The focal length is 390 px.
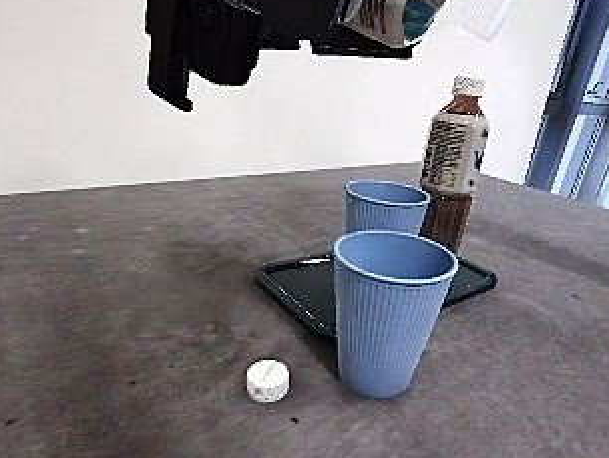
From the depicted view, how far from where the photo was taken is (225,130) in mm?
831

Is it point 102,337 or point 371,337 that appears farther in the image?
point 102,337

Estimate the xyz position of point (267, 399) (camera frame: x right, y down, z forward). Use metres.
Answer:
(-0.024, 0.123, 0.261)

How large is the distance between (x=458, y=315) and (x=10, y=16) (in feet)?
2.284

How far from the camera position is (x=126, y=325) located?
0.347 metres

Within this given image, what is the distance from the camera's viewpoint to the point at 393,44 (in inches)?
8.21

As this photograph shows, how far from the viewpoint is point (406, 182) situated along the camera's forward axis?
0.921m

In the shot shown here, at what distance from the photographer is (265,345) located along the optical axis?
0.325m

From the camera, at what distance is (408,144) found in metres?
1.130

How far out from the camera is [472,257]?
0.526 m

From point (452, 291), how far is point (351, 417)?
0.218 meters

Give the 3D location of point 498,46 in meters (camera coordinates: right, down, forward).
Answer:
(0.586, -0.511, 1.222)

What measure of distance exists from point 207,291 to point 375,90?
0.765 metres

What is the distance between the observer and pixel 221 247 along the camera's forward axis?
20.26 inches

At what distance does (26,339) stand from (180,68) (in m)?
0.265

